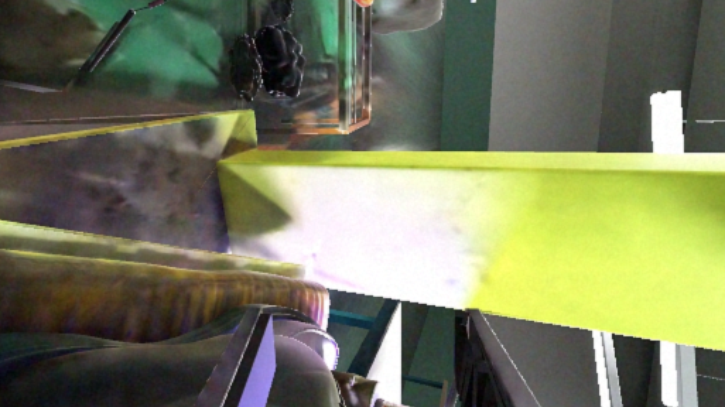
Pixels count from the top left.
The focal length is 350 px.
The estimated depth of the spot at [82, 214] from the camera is 318mm.
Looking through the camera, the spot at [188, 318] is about 225mm away.
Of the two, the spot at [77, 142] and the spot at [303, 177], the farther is the spot at [303, 177].
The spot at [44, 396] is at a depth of 99mm.
